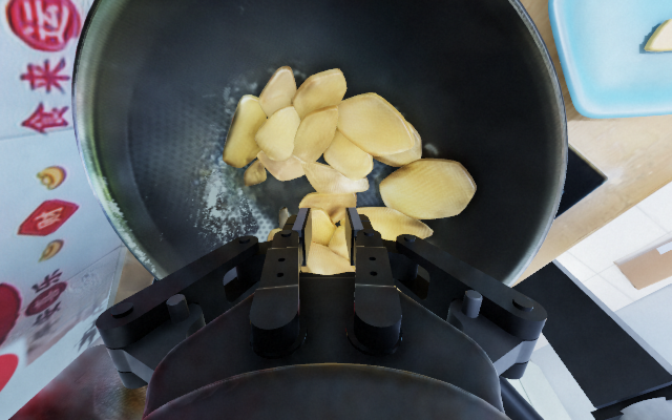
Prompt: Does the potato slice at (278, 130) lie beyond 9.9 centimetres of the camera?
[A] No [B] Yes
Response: B

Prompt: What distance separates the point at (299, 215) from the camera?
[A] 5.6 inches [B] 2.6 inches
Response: A

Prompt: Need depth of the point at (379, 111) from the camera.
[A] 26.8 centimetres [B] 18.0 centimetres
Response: B

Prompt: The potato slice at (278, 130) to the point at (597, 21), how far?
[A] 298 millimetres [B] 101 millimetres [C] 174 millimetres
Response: A

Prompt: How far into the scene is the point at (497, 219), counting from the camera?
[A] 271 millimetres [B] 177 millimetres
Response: B

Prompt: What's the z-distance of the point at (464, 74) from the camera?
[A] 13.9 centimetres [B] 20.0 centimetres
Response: A

